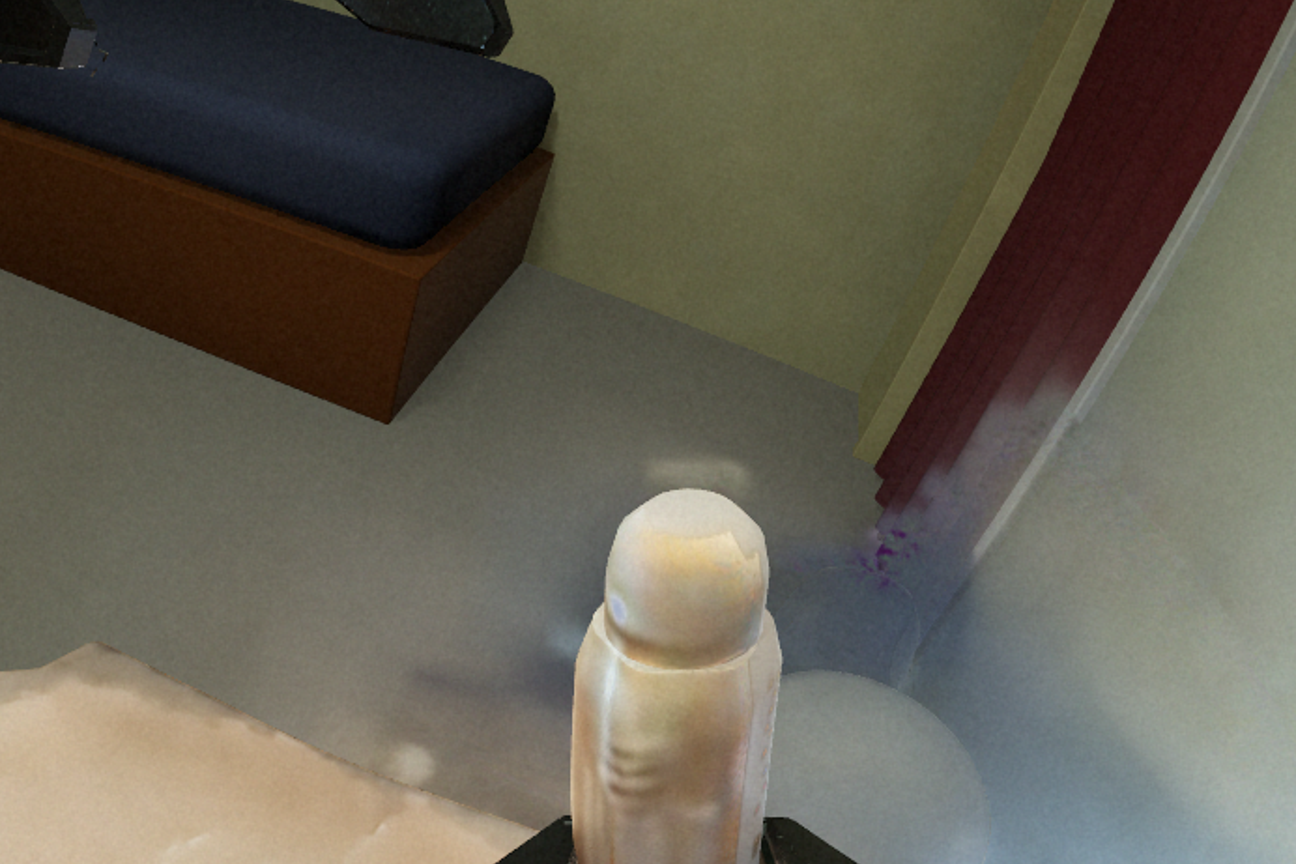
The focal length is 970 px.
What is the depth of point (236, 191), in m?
1.375
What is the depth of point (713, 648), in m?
0.063
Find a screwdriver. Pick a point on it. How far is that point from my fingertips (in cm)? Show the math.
Where the fingertips would meet: at (675, 834), depth: about 8.8 cm
Screwdriver: at (713, 666), depth: about 6.4 cm
Forward = object depth - fingertip depth = 6.4 - 8.8 = -2.4 cm
Right of the fingertips: about 0.2 cm
Down from the fingertips: about -2.1 cm
Straight-line distance = sqrt(forward^2 + right^2 + down^2) = sqrt((-2.4)^2 + 0.2^2 + (-2.1)^2) = 3.2 cm
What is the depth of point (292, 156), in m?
1.319
